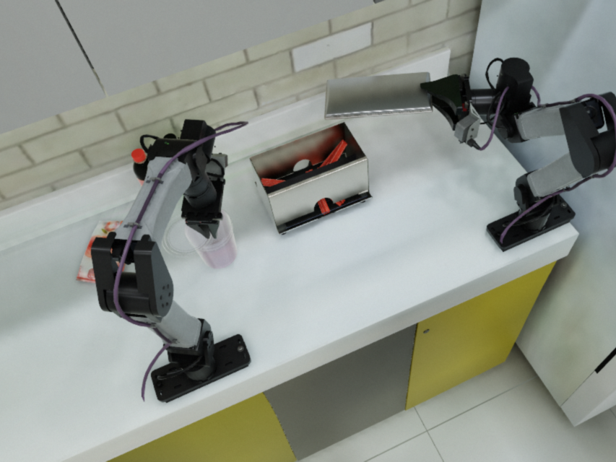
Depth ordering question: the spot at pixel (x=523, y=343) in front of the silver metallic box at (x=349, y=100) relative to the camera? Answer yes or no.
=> No
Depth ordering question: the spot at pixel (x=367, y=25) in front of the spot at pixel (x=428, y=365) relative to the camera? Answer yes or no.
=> Yes
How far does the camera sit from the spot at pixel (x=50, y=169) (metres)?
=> 1.34 metres
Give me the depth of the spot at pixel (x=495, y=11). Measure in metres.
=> 1.37 metres
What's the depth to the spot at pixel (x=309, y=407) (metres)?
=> 1.53 metres
